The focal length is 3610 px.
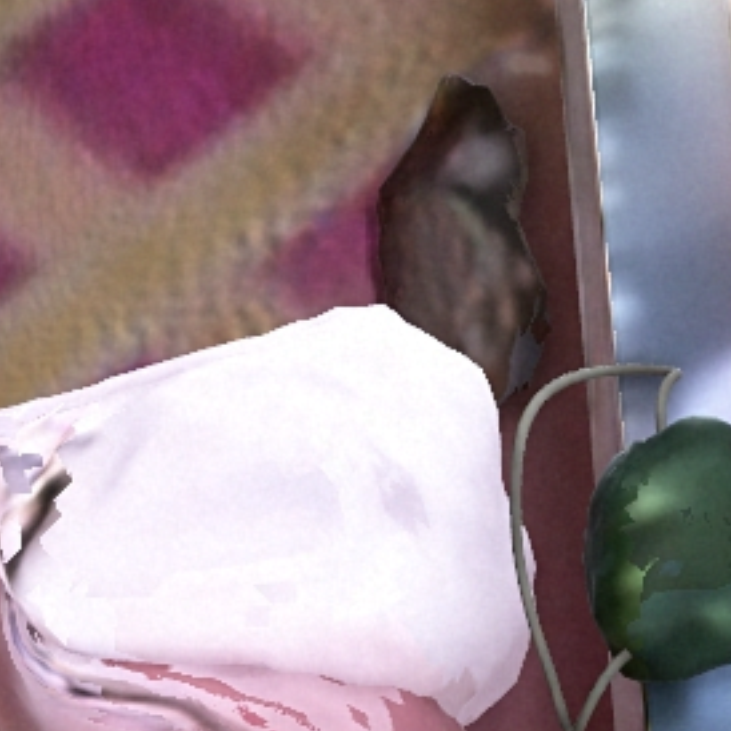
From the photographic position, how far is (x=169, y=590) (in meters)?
1.88

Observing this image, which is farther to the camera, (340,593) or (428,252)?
(428,252)

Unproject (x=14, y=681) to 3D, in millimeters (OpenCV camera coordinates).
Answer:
(-188, 169, 1936)

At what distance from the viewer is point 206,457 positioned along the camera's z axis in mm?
1891

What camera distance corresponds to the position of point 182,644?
1880 mm

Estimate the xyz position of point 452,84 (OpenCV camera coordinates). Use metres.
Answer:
(0.055, -0.179, 2.293)

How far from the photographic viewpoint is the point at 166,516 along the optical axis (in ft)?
6.18

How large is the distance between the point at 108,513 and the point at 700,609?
1.059 feet

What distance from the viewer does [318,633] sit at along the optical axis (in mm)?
1896

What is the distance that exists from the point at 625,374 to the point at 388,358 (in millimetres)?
128

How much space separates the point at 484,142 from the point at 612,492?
0.53 metres

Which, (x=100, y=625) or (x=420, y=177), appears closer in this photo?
(x=100, y=625)

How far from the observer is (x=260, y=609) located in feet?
6.20

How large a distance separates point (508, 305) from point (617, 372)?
277 millimetres

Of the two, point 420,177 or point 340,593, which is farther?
point 420,177

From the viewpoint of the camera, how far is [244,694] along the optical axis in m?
1.88

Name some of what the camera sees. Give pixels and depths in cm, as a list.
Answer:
- brownish-grey cloth [497,305]: 216.4 cm
- dark green pouch [697,489]: 176.1 cm

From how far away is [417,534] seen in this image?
1.92 meters
